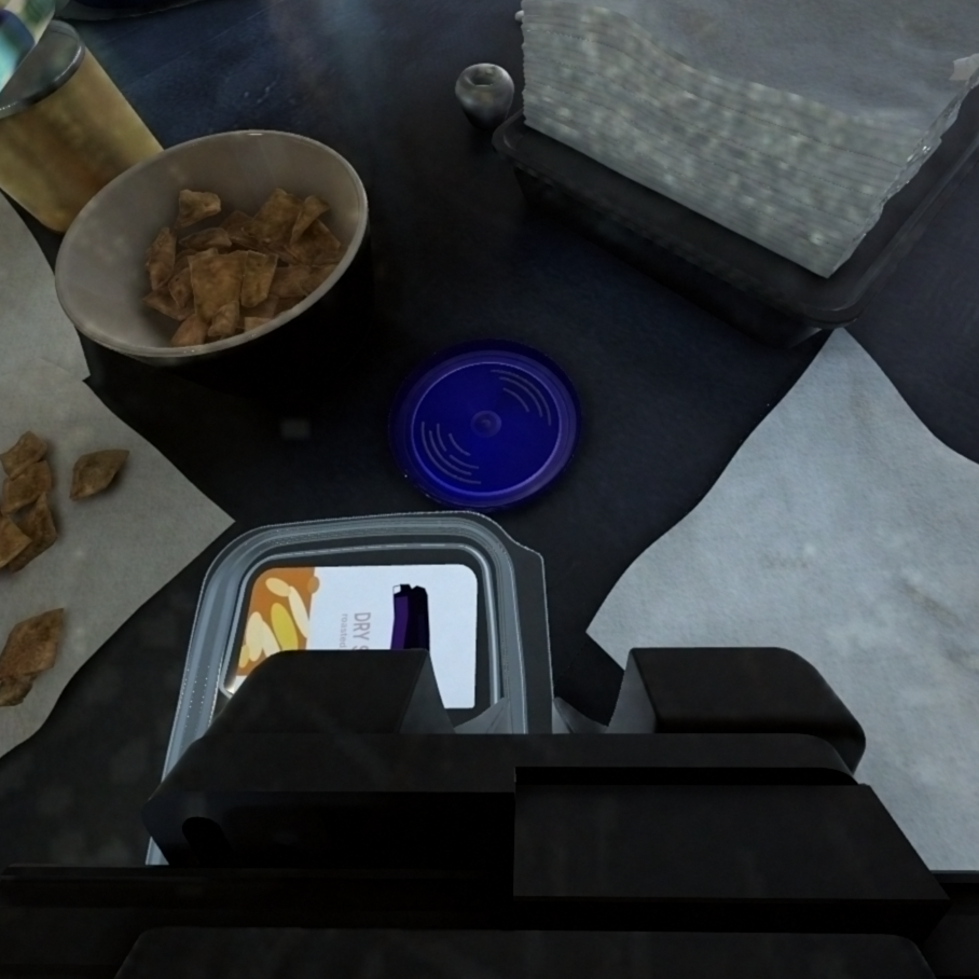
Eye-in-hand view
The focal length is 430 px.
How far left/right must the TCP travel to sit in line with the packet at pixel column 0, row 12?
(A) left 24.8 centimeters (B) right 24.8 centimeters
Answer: A
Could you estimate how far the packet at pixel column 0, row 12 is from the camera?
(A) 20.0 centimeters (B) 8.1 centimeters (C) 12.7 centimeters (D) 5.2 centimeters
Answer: A
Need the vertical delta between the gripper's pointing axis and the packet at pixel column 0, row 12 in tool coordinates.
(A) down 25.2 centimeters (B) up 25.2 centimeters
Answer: B
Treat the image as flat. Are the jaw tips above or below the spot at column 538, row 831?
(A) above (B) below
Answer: A
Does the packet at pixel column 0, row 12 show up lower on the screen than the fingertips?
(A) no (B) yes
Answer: A
